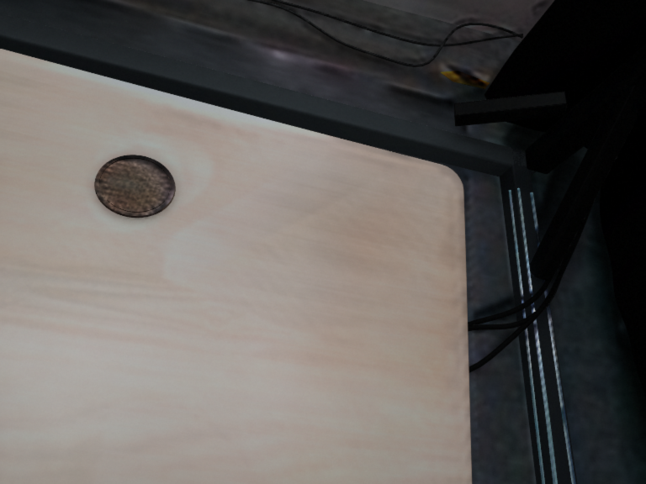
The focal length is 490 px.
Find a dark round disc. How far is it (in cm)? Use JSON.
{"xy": [137, 194], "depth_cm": 32.9}
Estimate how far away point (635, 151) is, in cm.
127.4
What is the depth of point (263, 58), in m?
1.242
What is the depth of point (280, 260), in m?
0.342
